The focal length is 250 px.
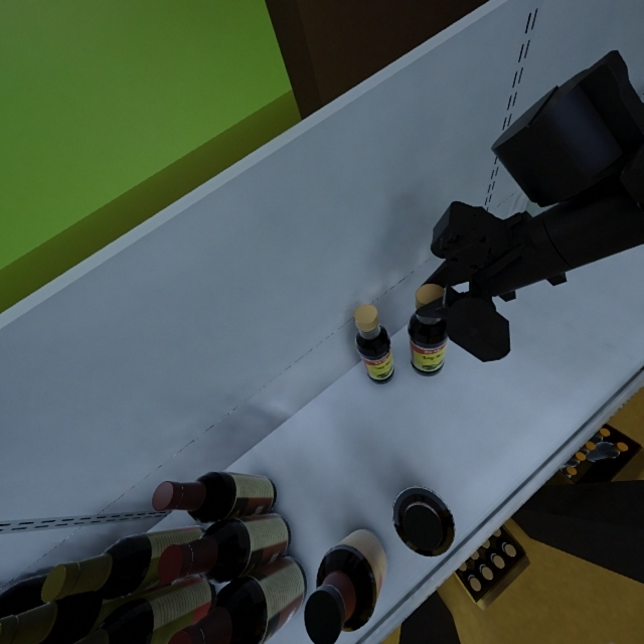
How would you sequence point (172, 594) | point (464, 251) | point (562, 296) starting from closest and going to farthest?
1. point (464, 251)
2. point (172, 594)
3. point (562, 296)

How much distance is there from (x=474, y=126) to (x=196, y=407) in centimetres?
57.3

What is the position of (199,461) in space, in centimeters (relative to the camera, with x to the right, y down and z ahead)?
(-23.6, 26.9, 47.8)

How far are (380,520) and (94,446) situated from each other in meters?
0.447

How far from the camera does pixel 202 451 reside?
463 mm

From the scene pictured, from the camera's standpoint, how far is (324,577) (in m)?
0.270

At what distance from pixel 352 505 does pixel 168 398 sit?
1.199 feet

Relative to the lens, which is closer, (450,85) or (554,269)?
(554,269)

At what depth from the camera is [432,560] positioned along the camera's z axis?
38.1cm

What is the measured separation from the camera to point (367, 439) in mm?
500

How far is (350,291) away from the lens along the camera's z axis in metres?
0.416

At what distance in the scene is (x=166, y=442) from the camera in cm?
39.3

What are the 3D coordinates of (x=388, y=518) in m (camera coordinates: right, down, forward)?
(0.114, 0.336, 0.423)

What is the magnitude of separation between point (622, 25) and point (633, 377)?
1.859ft

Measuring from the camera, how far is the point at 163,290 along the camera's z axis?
252 millimetres

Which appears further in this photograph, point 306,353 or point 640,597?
point 640,597

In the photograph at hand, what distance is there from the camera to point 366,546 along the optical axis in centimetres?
33.0

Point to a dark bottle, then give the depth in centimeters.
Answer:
(423, 537), 22.2 centimeters
